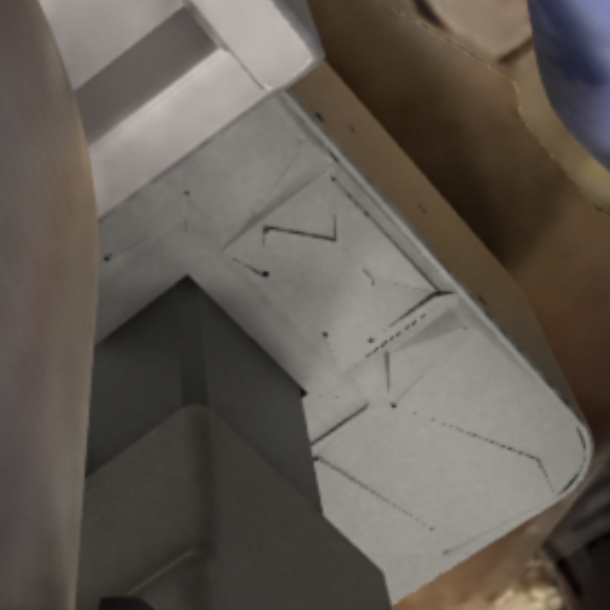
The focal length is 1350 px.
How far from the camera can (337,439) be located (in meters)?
0.92

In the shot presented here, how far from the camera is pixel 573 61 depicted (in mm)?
229

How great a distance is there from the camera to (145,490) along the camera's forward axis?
2.128ft

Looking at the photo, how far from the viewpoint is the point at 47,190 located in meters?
0.11

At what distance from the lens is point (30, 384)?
0.302 feet

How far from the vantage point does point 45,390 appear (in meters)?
0.10

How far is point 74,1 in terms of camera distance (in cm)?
25.4

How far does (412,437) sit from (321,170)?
0.21 metres

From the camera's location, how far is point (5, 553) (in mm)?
77

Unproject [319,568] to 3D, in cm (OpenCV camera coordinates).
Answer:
(0.7, 13.1, 67.5)

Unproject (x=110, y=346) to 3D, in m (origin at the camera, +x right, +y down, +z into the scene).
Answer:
(-0.123, 0.026, 0.845)

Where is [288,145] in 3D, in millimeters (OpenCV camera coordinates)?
(-10, -95, 803)

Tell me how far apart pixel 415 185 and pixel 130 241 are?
9.15 inches

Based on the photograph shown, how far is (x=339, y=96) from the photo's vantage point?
3.034ft
